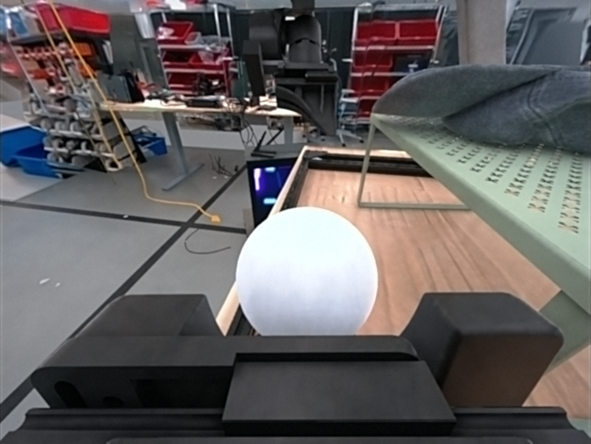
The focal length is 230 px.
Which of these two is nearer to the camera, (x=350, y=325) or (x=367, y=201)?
(x=350, y=325)

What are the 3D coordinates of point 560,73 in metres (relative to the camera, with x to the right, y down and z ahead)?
(0.183, -0.103, 0.156)

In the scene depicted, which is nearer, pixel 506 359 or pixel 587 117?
pixel 506 359

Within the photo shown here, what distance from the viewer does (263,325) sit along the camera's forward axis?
0.253ft

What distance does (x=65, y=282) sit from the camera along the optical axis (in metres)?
1.325

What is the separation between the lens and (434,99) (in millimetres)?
199

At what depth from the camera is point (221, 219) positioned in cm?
186.8

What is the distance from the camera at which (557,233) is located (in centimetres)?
9.3

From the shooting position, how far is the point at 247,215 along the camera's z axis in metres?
1.689

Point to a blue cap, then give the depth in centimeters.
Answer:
(546, 109), 15.9 centimeters

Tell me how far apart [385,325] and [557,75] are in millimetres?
232

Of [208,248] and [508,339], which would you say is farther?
[208,248]

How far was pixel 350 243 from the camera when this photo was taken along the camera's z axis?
0.259 ft

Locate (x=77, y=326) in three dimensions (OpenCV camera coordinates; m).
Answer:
(-1.070, 0.510, 1.105)

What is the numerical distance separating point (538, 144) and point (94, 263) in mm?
1989

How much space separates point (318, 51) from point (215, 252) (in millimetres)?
1393

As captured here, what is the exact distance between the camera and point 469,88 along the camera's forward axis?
18.0 cm

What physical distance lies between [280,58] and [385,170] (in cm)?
31.5
